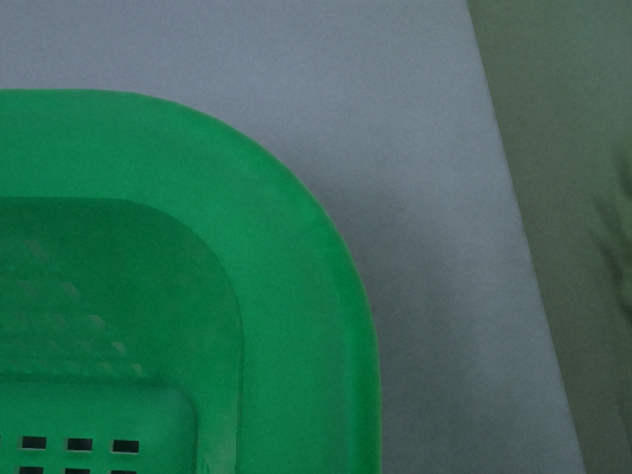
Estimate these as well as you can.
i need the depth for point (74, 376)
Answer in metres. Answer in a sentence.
The distance between the camera and point (74, 376) comes out to 0.177 m.
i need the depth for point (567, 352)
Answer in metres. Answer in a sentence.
The distance between the camera and point (567, 352) comes out to 0.258 m.
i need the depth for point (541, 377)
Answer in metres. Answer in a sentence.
The distance between the camera and point (541, 377) comes out to 0.198 m.
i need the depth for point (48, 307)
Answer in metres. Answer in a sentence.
The distance between the camera and point (48, 307) comes out to 0.131 m.
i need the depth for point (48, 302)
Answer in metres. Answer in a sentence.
The distance between the camera and point (48, 302) comes out to 0.131 m.
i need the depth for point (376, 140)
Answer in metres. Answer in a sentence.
The distance between the camera and point (376, 140) comes out to 0.211 m.
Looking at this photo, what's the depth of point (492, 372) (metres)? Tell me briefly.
Looking through the camera, point (492, 372) is about 0.198 m away.
